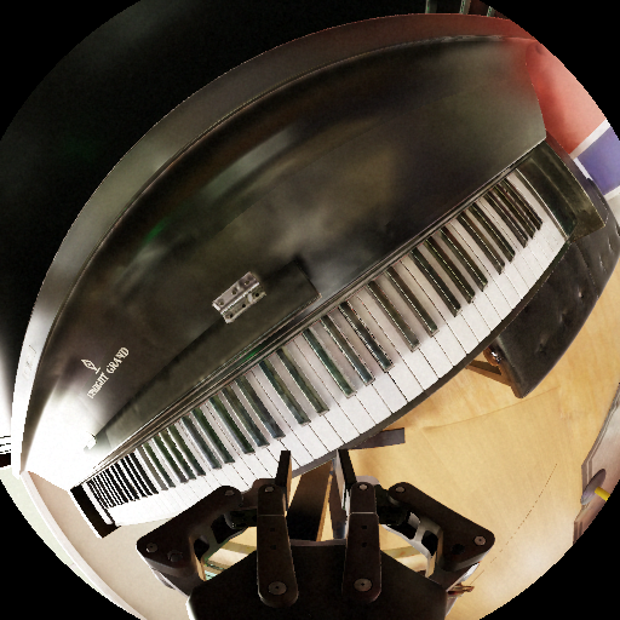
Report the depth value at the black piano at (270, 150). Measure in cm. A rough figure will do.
14 centimetres
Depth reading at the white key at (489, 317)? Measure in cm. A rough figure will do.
25 centimetres
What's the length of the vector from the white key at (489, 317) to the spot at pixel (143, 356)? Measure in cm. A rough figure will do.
40 centimetres
